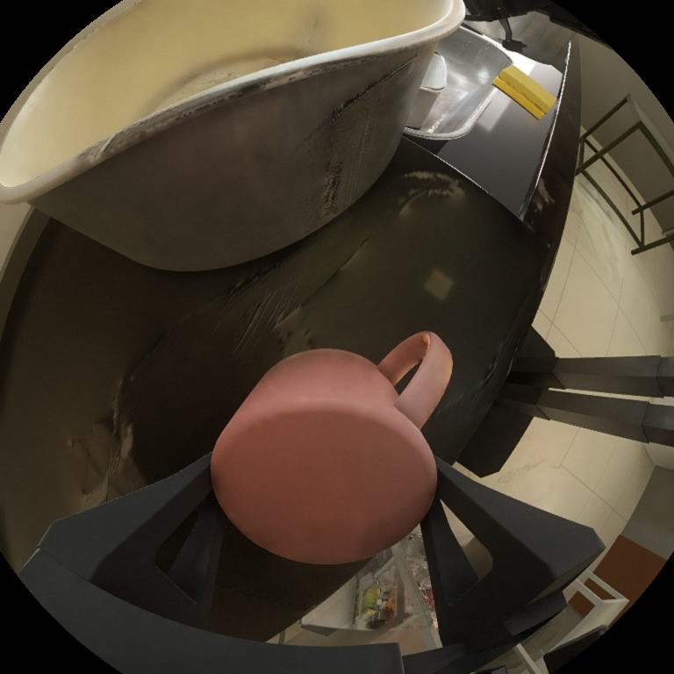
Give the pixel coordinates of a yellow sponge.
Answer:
(513, 81)

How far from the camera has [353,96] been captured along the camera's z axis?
9.3cm

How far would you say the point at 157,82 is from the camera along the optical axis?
0.705ft

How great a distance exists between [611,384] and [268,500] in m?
0.663

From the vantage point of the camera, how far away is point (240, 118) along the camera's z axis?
7.8cm

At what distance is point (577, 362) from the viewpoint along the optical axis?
0.465 m

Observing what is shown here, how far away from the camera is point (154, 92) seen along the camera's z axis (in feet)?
0.741

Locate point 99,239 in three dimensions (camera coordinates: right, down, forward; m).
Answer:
(-0.169, -0.070, 0.135)

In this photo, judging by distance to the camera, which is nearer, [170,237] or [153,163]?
[153,163]

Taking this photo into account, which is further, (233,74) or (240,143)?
(233,74)

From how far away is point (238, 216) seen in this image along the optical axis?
145 millimetres

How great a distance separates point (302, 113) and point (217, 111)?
0.038m

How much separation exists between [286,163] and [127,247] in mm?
129

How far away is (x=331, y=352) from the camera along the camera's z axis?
0.124 metres

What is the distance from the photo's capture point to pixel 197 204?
0.118m

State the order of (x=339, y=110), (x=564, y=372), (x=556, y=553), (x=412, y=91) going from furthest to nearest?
(x=564, y=372) > (x=412, y=91) > (x=339, y=110) > (x=556, y=553)

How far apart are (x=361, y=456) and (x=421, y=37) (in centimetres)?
17.3

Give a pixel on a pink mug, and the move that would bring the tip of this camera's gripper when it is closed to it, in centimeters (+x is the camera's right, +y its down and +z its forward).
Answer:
[296,436], offset (-0.6, -2.3, -3.1)

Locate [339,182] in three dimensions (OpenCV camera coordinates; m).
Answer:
(0.002, -0.105, 0.168)
